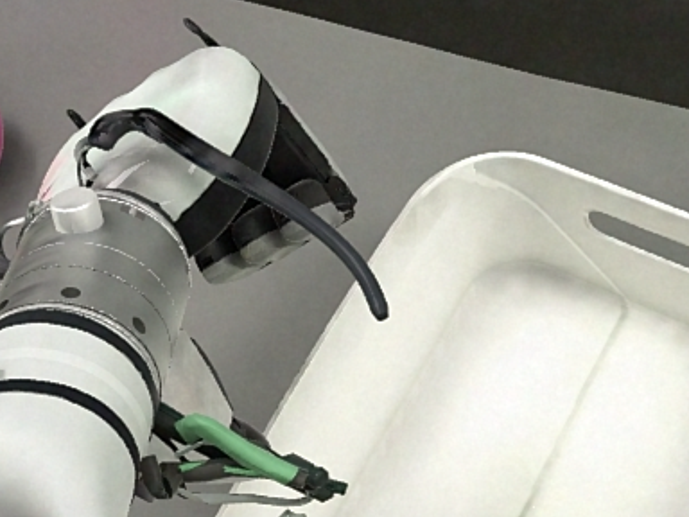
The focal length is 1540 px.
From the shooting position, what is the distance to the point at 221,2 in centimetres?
93.1

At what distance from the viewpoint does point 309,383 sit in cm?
69.7

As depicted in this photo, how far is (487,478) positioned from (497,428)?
0.027m

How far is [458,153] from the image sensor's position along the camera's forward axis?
0.848m

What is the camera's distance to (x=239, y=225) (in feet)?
1.908

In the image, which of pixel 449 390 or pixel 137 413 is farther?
pixel 449 390

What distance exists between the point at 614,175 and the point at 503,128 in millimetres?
69

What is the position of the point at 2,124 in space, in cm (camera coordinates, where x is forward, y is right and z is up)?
(88.4, -19.1, 7.4)

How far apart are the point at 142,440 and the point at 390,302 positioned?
12.09 inches

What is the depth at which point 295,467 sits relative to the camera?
43.6 cm

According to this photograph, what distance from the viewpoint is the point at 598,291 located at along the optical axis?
30.92 inches

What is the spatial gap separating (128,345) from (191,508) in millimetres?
340

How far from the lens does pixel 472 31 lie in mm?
1213

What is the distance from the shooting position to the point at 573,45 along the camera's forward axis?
46.23 inches

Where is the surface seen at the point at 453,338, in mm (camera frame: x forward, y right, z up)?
(790, 56, -41)
